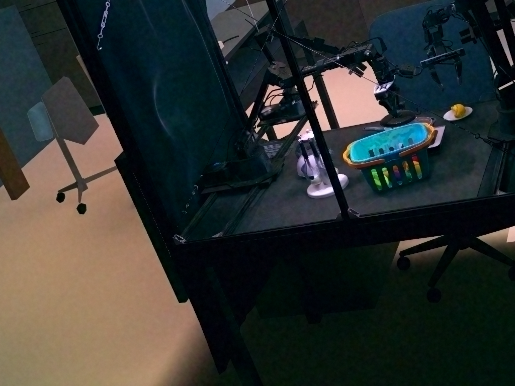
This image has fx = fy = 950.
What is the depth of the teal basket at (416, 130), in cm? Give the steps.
Actual size ≈ 18.9 cm
Edge pixels: (384, 130), (401, 185)
Apparent size = √((401 - 384)² + (185 - 130)²) = 58 px
Depth = focal length × actual size / apparent size = 950 × 18.9 / 58 = 309.6 cm
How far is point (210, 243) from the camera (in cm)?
302.0
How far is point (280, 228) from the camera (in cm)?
290.5
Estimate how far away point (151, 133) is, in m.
3.08
